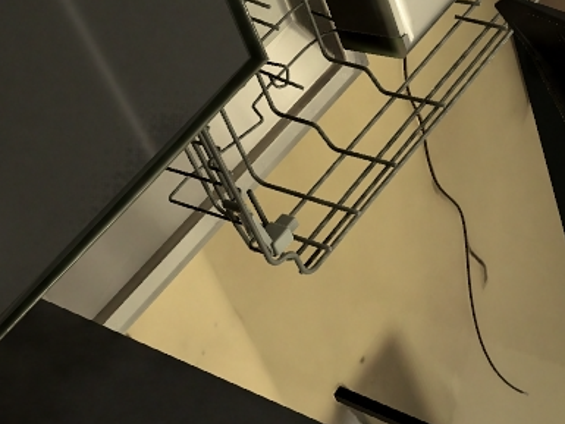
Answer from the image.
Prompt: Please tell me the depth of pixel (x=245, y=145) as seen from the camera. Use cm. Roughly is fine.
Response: Approx. 130 cm

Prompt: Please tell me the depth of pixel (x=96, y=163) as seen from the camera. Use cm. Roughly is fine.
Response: Approx. 29 cm

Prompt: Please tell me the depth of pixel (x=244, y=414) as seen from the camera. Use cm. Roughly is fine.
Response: Approx. 65 cm

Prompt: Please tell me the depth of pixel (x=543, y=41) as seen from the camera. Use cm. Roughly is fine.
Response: Approx. 55 cm

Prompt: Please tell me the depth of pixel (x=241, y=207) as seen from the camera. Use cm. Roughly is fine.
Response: Approx. 67 cm

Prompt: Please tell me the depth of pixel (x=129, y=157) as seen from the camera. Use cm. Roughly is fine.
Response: Approx. 30 cm

